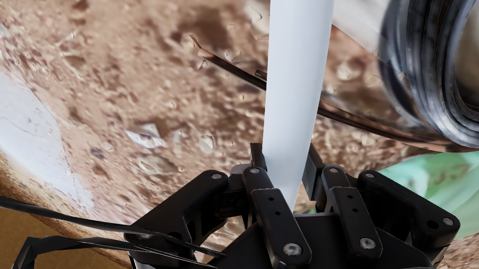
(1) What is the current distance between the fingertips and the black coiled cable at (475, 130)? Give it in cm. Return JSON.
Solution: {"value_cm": 27.2}
